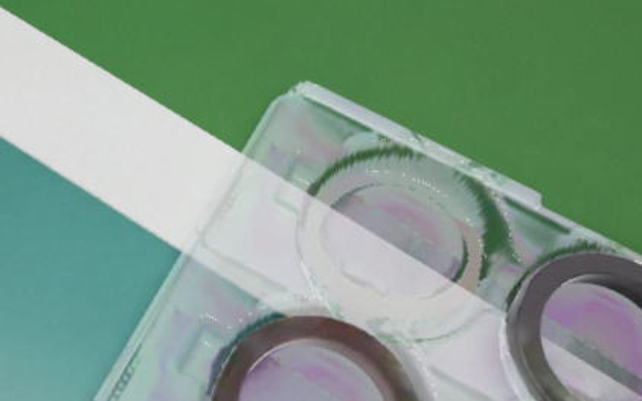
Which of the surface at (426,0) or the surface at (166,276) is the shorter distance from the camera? the surface at (166,276)
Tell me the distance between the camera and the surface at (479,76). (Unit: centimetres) about 31.1 cm
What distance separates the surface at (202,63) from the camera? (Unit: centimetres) about 28.8 cm
